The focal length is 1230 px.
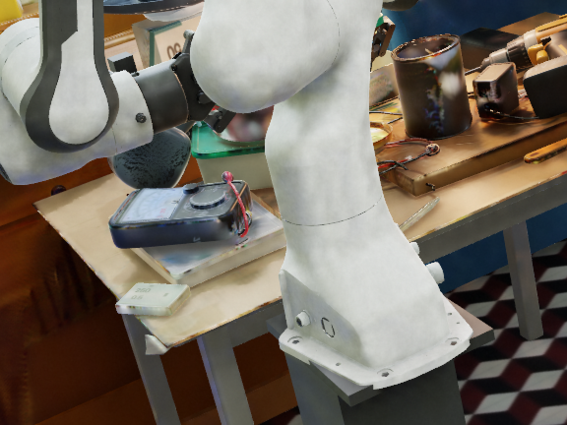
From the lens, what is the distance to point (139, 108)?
138.0cm

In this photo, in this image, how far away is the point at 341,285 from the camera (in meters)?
1.23

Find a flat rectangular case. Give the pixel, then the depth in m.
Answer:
(136, 301), 1.480 m

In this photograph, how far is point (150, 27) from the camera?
2047 mm

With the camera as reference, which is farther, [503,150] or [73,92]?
[503,150]

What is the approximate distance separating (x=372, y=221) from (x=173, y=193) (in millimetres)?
416

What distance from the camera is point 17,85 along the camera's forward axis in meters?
1.27

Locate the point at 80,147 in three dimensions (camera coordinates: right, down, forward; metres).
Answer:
(-0.209, -0.067, 1.267)

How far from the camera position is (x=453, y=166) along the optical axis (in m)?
1.61

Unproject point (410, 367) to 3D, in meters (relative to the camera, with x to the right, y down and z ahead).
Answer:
(0.126, 0.153, 1.209)

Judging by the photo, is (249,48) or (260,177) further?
(260,177)

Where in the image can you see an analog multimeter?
(223, 211)

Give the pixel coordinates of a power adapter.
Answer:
[492,91]

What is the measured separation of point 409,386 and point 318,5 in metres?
0.43

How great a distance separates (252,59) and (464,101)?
2.137 ft

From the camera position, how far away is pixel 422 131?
1696 mm

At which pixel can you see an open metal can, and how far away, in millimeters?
(435, 61), 1648 millimeters

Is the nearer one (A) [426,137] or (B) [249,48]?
(B) [249,48]

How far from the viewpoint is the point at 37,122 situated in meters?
1.24

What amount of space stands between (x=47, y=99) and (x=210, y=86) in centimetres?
19.2

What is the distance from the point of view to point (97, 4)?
3.994 feet
